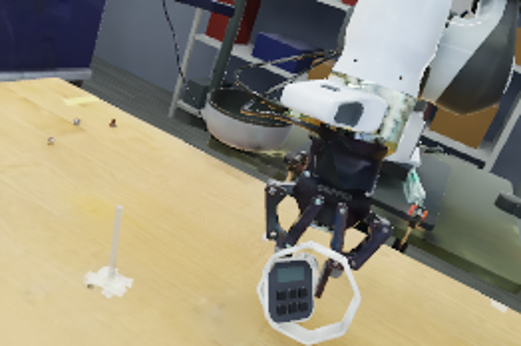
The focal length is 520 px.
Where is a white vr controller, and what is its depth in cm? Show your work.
Position in the image: (285, 299)
Edge pixels: (264, 270), (353, 315)
Size in the image = √((353 − 264)² + (315 − 270)²) = 100 px
True size ≈ 9.1 cm
Distance from the camera = focal length × true size / size in the image = 520 × 9.1 / 100 = 47.3 cm
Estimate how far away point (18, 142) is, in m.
0.794
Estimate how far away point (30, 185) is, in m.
0.692
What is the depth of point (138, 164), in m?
0.851
